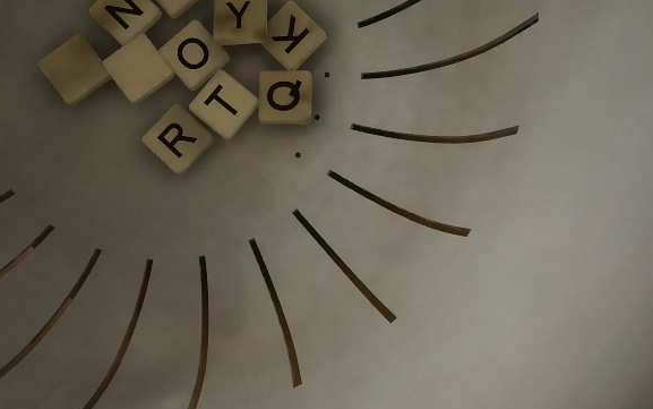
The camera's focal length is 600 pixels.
Can you tell how far point <522, 215> is from the camera, in mm?
Answer:
Somewhere near 124 millimetres.
From the camera, how far is point <157, 113>, in mm?
Answer:
Around 216 millimetres.
what is distance of point <496, 281> to the camera
In mm, please.
Answer:
Approximately 116 millimetres.
how far away is point <172, 349> from the camera in this shot
In mm, please.
Answer:
Its depth is about 183 millimetres.
Estimate how far from the lens point <246, 292> is. In mm, please.
Answer:
Roughly 200 millimetres from the viewpoint.
